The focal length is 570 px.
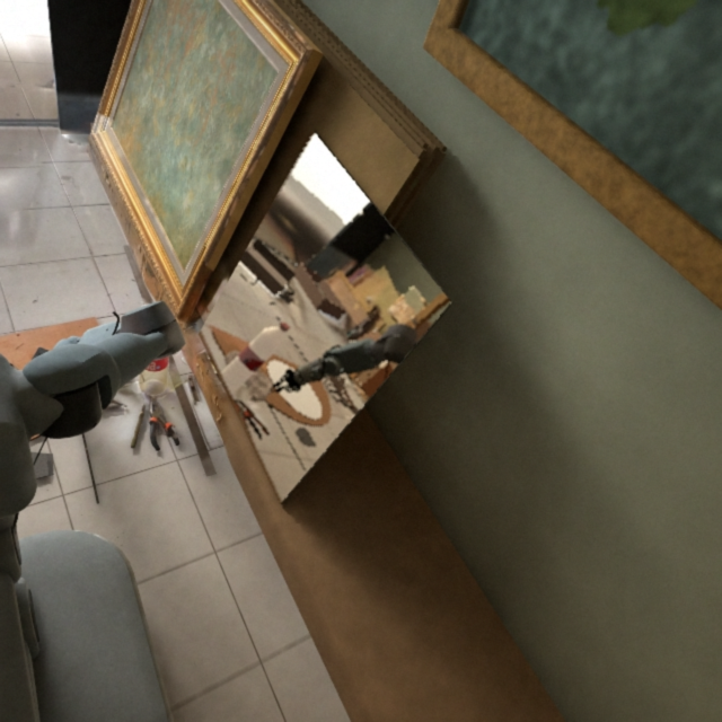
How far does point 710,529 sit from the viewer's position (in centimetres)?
100.0

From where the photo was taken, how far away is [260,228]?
1645mm

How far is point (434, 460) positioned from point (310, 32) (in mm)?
1213

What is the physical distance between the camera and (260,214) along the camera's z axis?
1.68 m

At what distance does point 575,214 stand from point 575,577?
790 mm

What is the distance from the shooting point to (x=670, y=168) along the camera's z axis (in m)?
0.91

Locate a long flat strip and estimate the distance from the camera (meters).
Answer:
(203,454), 1.707 meters

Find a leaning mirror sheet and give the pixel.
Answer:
[291, 372]

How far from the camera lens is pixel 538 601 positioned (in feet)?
4.58

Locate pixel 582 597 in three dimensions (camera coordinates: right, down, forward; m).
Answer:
(0.496, 0.529, 1.276)

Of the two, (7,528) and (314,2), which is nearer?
(7,528)

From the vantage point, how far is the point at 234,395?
172.3 cm

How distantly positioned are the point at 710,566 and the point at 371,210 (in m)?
0.99

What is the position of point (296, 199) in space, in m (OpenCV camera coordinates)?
(-0.174, -0.435, 1.534)

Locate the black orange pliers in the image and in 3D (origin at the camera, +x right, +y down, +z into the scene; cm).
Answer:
(153, 429), at (-61.7, 20.3, 169.9)

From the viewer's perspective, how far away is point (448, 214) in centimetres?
136.9

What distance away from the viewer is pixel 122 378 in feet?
3.22

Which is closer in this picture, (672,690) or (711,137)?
(711,137)

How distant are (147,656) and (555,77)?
4.399 ft

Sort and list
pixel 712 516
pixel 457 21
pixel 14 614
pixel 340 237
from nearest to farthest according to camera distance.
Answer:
pixel 14 614, pixel 712 516, pixel 457 21, pixel 340 237
